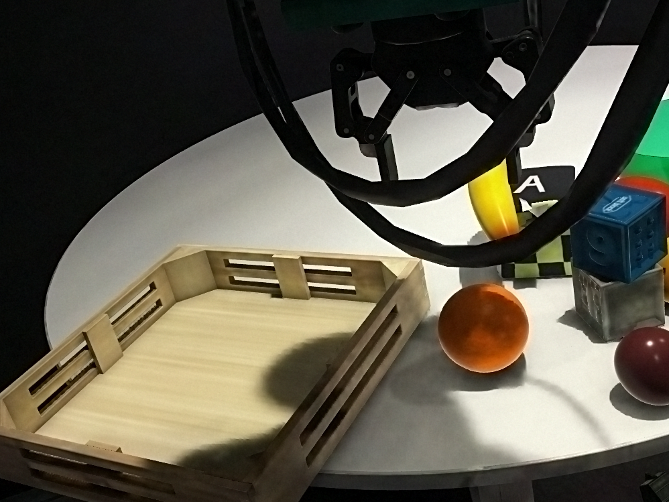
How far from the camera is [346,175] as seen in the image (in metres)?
0.213

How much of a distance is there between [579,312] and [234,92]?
3.346 feet

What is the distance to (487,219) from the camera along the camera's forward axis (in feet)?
2.403

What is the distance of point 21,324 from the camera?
1682 millimetres

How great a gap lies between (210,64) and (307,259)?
849 mm

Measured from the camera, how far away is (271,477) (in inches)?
22.80

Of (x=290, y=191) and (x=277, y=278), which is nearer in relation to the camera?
(x=277, y=278)

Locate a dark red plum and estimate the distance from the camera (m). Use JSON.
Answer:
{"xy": [645, 375], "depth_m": 0.597}

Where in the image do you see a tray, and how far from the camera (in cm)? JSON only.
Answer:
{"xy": [153, 407], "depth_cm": 74.3}

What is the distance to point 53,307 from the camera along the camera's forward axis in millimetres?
966

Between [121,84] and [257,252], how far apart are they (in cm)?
81.3

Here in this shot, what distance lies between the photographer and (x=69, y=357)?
2.823ft

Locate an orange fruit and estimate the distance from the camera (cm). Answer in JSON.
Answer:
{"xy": [470, 330], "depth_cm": 66.0}

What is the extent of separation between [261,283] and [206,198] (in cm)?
30.8

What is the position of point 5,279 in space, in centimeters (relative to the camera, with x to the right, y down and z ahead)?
(-62.5, 5.5, 163.7)

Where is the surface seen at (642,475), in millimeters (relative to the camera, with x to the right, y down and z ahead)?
(552, 402, 1540)

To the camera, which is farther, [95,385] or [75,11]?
[75,11]

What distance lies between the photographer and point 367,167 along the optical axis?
44.60 inches

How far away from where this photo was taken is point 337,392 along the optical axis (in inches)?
25.96

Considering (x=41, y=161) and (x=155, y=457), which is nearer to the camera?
(x=155, y=457)
